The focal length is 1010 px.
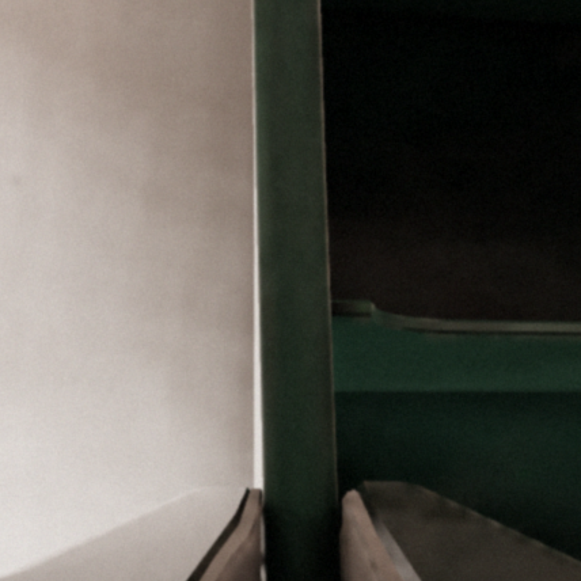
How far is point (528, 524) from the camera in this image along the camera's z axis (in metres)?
0.14

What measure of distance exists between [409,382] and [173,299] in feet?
0.12

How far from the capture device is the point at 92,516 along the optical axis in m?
0.14

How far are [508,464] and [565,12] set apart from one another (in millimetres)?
68

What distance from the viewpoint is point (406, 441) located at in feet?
0.47

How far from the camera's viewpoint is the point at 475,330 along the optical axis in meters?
0.07

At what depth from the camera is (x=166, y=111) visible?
0.478 feet

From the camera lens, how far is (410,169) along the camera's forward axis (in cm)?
14.8

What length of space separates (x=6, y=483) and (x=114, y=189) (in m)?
0.04

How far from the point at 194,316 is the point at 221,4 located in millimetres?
47

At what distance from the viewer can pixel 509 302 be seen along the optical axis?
14.7 centimetres

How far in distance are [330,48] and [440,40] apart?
0.02m

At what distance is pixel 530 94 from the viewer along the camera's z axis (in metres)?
0.15

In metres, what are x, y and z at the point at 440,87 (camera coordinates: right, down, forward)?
(0.023, -0.031, 0.151)

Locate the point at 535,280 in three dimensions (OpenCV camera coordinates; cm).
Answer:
(3.6, -0.2, 14.8)

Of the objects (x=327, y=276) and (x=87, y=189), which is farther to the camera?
(x=87, y=189)

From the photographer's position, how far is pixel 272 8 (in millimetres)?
60

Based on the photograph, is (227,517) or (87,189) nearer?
(227,517)

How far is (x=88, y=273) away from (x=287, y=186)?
0.284ft

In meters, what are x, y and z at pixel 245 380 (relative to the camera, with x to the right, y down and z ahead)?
(-0.006, 0.013, 0.142)
